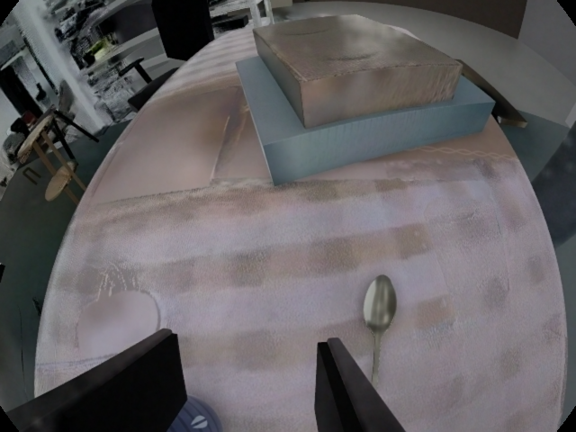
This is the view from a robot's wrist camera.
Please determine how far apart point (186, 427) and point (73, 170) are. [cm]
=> 179.4 cm
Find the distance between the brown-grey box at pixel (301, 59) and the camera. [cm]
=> 18.5 cm
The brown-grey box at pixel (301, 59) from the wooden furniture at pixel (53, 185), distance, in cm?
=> 193.0 cm
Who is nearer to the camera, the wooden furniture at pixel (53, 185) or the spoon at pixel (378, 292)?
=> the spoon
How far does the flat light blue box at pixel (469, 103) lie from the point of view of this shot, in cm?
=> 20.6 cm
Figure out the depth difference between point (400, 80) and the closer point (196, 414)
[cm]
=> 6.7 cm
